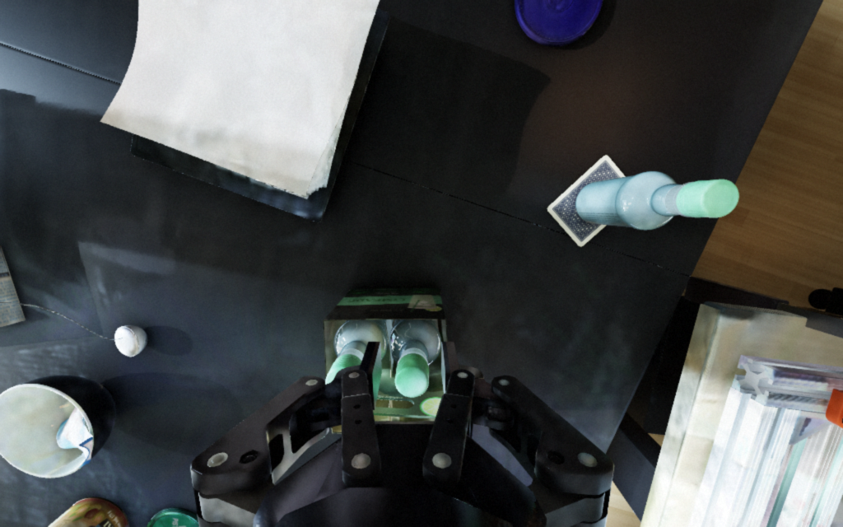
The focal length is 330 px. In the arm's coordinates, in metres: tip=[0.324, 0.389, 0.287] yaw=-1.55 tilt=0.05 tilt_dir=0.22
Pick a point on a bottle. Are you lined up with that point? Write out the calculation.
Bottle: at (638, 205)
Going straight down, the gripper lands at: (417, 283)
Error right in the image ≈ 0.187 m
Error up in the image ≈ 0.092 m
Image right, in the arm's axes = (cos(yaw), sin(yaw)) = (cos(-1.55), sin(-1.55)) = (0.021, -1.000)
Image up, in the arm's axes = (-sin(yaw), cos(yaw)) = (1.000, 0.021)
Move = error right × image right + error up × image up = 0.187 × (0.021, -1.000) + 0.092 × (1.000, 0.021) = (0.096, -0.185) m
New position = tip + move = (0.324, 0.389) + (0.096, -0.185) = (0.420, 0.204) m
Distance to move = √(0.096² + (-0.185)²) = 0.208 m
Lined up (within 0.02 m)? 0.208 ≥ 0.02, so no
